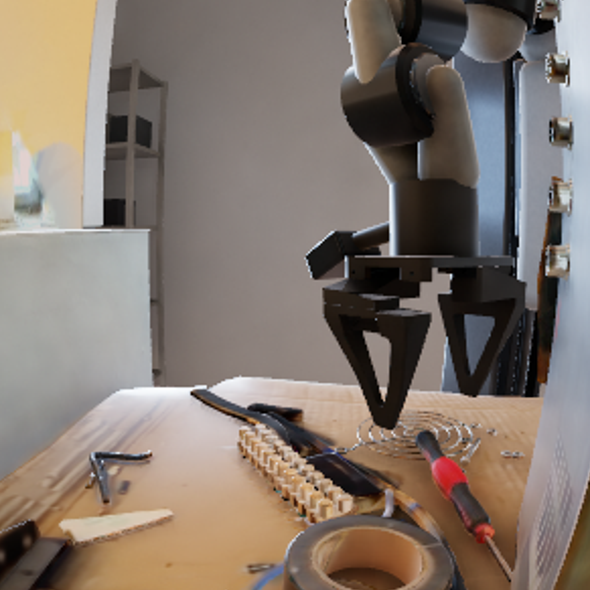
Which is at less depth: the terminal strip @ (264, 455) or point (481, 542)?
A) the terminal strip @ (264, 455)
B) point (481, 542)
B)
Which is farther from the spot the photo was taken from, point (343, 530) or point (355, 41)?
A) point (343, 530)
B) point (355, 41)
B)
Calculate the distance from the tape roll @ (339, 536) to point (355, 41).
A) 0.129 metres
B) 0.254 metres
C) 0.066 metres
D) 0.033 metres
B)
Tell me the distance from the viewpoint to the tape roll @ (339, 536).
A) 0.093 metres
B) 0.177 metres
B)
